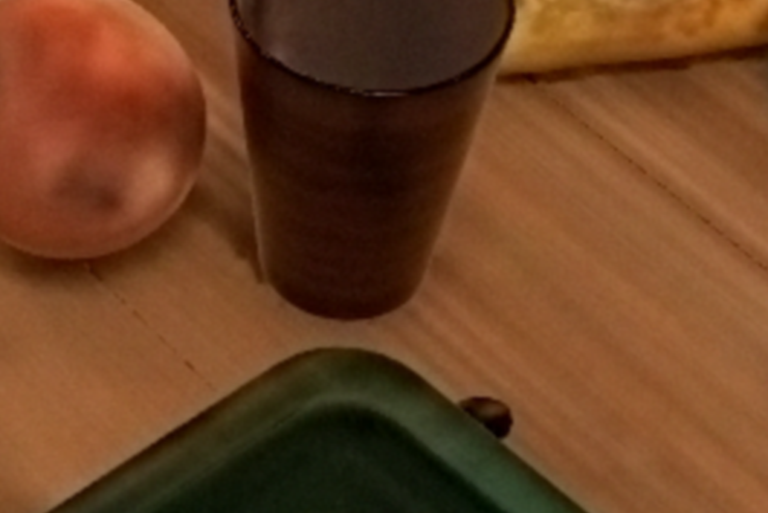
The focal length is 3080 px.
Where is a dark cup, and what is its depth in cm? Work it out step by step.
Pixel: (378, 102)
Endpoints: (238, 69), (469, 150)
Size in the image = √((469 − 238)² + (150 − 69)²) = 245 px
Actual size ≈ 6.6 cm
Depth = focal length × actual size ÷ size in the image = 3080 × 6.6 ÷ 245 = 83.0 cm
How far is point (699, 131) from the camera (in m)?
0.918
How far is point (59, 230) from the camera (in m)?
0.833
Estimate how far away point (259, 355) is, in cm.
84.8
